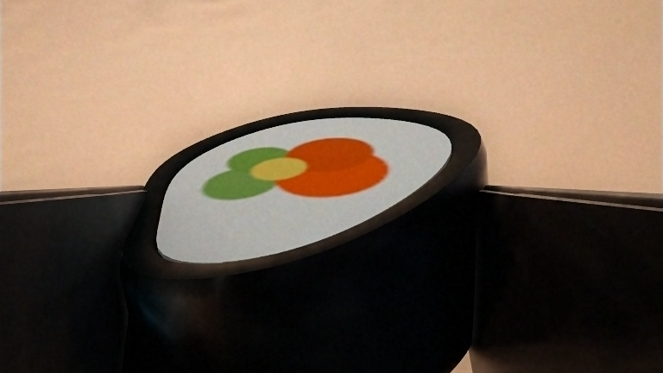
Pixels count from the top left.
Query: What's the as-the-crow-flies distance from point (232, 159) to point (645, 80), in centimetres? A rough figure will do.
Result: Approx. 8 cm.
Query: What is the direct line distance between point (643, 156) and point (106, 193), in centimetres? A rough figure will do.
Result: Approx. 10 cm.
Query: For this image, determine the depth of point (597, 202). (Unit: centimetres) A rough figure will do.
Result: Approx. 5 cm.
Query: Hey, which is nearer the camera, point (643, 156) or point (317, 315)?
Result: Point (317, 315).
